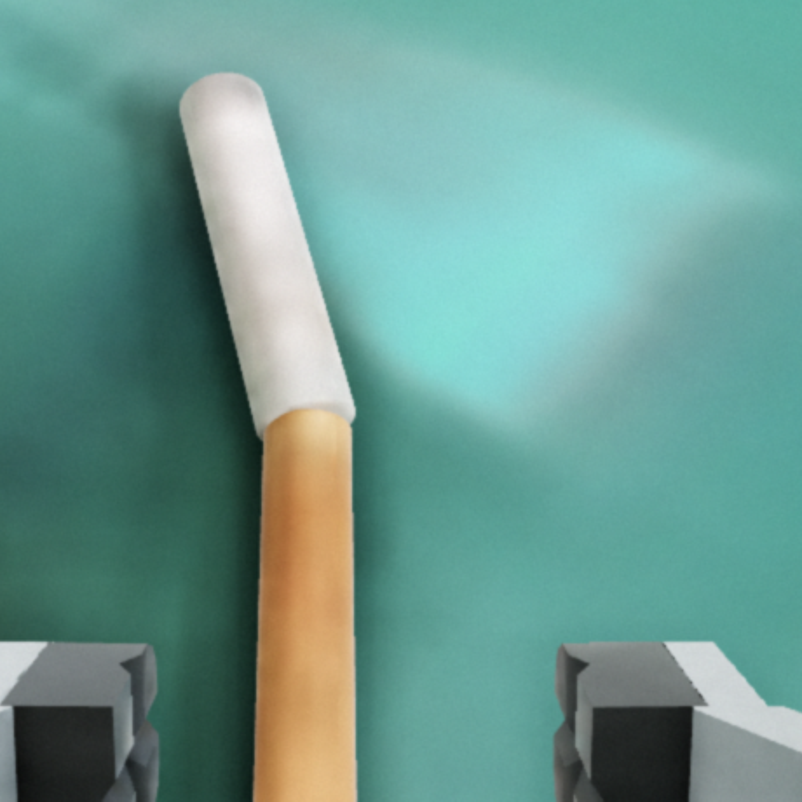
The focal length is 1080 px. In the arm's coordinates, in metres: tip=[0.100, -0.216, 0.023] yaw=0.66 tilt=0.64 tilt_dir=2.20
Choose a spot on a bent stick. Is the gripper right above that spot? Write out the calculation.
Bent stick: pixel (302, 520)
Spot straight below the gripper: (353, 745)
Error right in the picture ≈ -0.008 m
Error up in the picture ≈ 0.026 m
Picture right, in the arm's axes = (cos(yaw), sin(yaw)) = (cos(0.66), sin(0.66)) = (0.790, 0.613)
Picture up, in the arm's axes = (-sin(yaw), cos(yaw)) = (-0.613, 0.790)
Move = error right * picture right + error up * picture up = -0.008 * (0.790, 0.613) + 0.026 * (-0.613, 0.790) = (-0.022, 0.016) m
Goal = tip + move = (0.100, -0.216) + (-0.022, 0.016) = (0.078, -0.200) m
Distance to move = sqrt((-0.022)^2 + 0.016^2) = 0.027 m
Lined up (within 0.02 m)? 0.027 >= 0.02, so no
